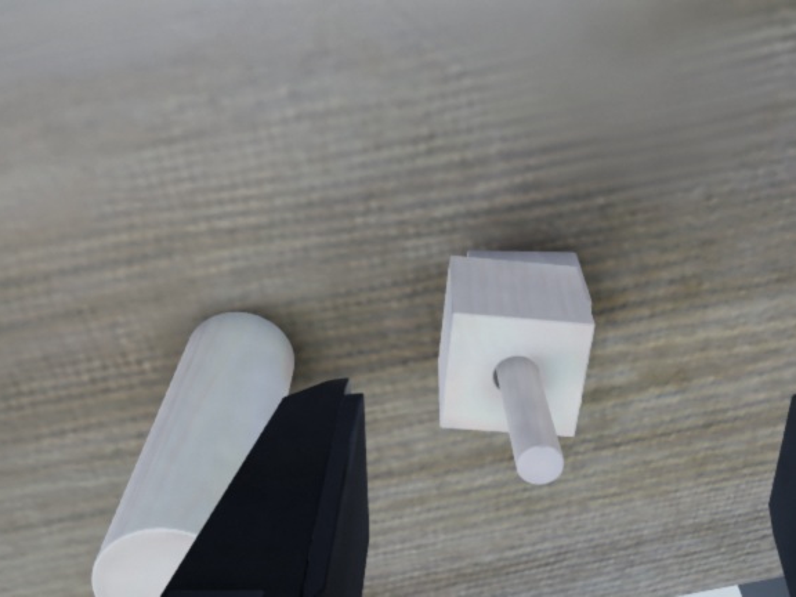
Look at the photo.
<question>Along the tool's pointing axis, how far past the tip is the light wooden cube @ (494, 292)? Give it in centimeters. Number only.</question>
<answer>8.3</answer>
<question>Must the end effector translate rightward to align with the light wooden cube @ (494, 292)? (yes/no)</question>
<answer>no</answer>
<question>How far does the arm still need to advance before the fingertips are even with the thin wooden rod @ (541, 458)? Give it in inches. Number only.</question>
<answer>1.4</answer>
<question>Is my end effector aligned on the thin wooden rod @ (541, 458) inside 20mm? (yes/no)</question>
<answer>no</answer>
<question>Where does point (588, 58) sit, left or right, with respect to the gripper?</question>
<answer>right</answer>
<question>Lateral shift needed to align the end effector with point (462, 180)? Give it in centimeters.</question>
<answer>left by 2.0</answer>
